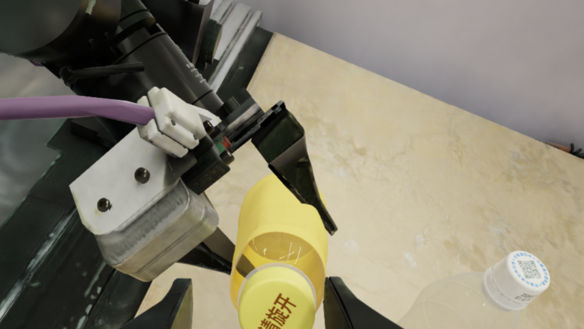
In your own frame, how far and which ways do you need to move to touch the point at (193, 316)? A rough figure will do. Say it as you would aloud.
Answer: Left by five centimetres, down by eleven centimetres and forward by twenty-seven centimetres
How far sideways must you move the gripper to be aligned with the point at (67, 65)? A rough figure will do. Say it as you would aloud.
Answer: Left by eight centimetres
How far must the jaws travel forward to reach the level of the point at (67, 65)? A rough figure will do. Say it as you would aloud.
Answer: Four centimetres
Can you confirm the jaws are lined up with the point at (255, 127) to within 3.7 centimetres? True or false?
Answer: False
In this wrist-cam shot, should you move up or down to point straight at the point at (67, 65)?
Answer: Up
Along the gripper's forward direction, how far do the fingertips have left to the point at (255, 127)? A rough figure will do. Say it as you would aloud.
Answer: Five centimetres
